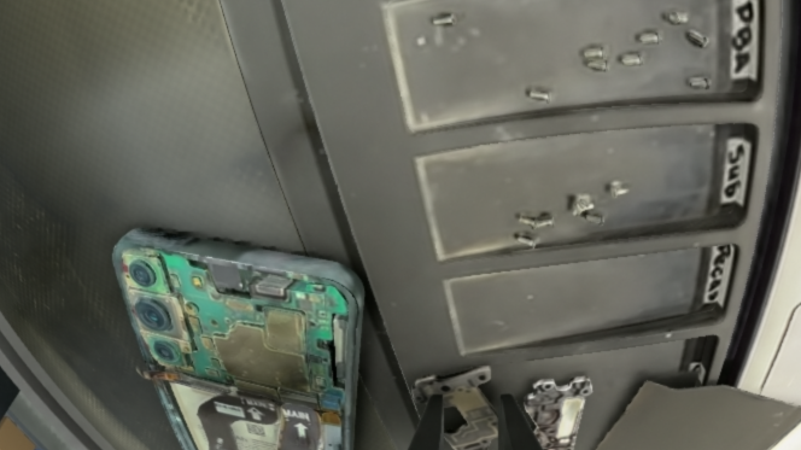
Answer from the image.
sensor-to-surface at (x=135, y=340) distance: 12.9 cm.
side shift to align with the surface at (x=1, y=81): Left by 12.6 cm.
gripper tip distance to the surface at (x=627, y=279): 5.6 cm.
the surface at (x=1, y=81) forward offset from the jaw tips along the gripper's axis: 1.2 cm.
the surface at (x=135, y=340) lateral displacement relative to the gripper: Left by 11.0 cm.
